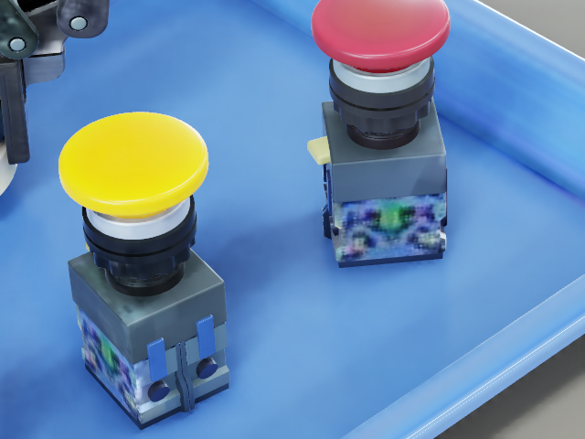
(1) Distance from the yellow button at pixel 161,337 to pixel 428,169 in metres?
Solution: 0.094
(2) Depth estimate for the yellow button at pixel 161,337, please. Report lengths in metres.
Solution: 0.601
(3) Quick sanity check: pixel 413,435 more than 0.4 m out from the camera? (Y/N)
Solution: Y
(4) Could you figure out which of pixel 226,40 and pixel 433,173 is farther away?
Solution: pixel 226,40
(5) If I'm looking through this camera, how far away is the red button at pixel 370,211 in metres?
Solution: 0.653
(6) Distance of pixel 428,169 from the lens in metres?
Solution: 0.644
